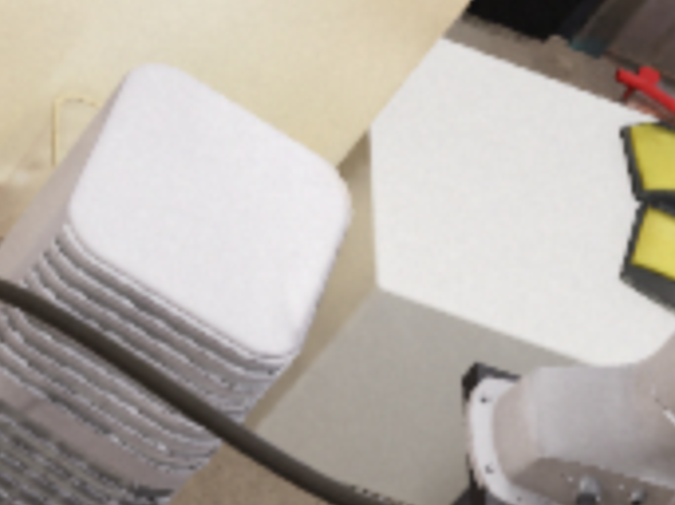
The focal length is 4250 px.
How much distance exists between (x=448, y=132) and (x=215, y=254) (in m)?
0.824

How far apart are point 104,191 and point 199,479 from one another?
77.5 centimetres

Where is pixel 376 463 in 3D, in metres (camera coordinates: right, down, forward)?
(0.045, 0.243, 4.907)

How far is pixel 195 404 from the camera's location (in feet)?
12.372

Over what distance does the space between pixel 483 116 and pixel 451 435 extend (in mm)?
382

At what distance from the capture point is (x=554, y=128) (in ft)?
16.476

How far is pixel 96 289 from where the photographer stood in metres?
4.092

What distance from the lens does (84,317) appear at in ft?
13.502

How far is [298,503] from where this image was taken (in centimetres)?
487.8

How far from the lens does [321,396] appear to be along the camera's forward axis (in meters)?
4.817

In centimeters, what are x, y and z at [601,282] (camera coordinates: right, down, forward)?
(30.2, 3.4, 488.6)

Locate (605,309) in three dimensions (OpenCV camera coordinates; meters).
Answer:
(0.305, 0.065, 4.859)

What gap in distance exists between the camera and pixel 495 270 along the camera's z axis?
480.2cm

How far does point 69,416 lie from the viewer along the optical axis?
420.2 cm

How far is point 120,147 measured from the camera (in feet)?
13.671

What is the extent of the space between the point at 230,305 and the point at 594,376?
0.526 meters

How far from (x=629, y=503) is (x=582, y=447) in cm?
6.4
